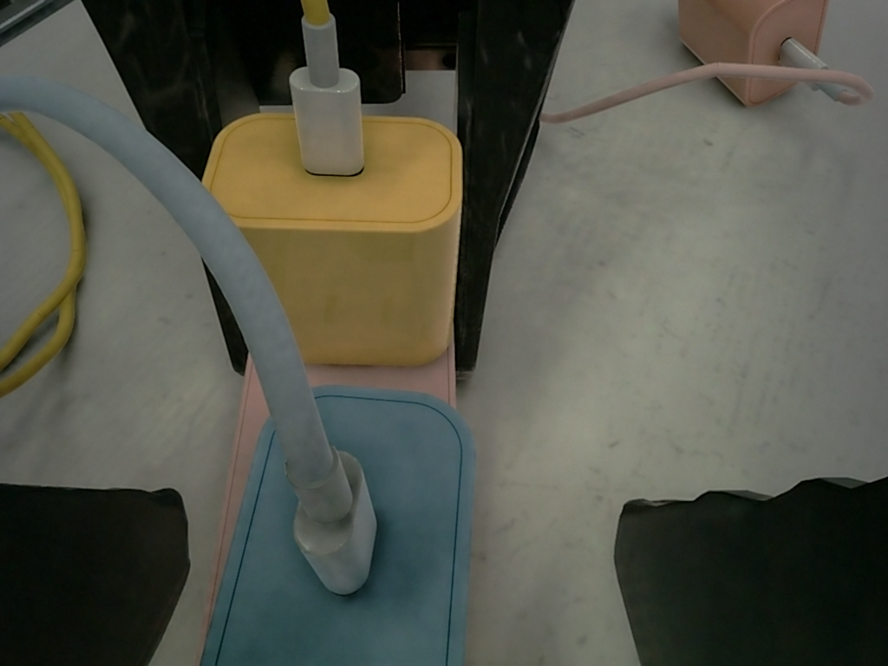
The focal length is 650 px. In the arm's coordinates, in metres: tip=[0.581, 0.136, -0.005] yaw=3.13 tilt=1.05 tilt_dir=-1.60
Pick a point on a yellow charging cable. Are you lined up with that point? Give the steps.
Yellow charging cable: at (7, 386)
Spot straight below the gripper: (405, 548)
Gap right in the picture ≈ -0.090 m
Gap up in the picture ≈ 0.038 m
Picture right, in the arm's axes = (cos(yaw), sin(yaw)) = (cos(3.13), sin(3.13)) = (-1.000, 0.012)
Picture up, in the arm's axes = (-sin(yaw), cos(yaw)) = (-0.012, -1.000)
Move = gap right × picture right + gap up × picture up = -0.090 × (-1.000, 0.012) + 0.038 × (-0.012, -1.000) = (0.090, -0.039) m
Goal = tip + move = (0.581, 0.136) + (0.090, -0.039) = (0.671, 0.097) m
Distance to move = √(0.090² + (-0.039)²) = 0.098 m
Lined up (within 0.02 m)? 0.098 ≥ 0.02, so no
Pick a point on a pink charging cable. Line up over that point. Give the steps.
Pink charging cable: at (784, 75)
Spot straight below the gripper: (405, 548)
Gap right in the picture ≈ 0.091 m
Gap up in the picture ≈ 0.110 m
Picture right, in the arm's axes = (cos(yaw), sin(yaw)) = (cos(3.13), sin(3.13)) = (-1.000, 0.012)
Picture up, in the arm's axes = (-sin(yaw), cos(yaw)) = (-0.012, -1.000)
Move = gap right × picture right + gap up × picture up = 0.091 × (-1.000, 0.012) + 0.110 × (-0.012, -1.000) = (-0.092, -0.109) m
Goal = tip + move = (0.581, 0.136) + (-0.092, -0.109) = (0.489, 0.027) m
Distance to move = √((-0.092)² + (-0.109)²) = 0.143 m
Lined up before the move (within 0.02 m)? 0.143 ≥ 0.02, so no
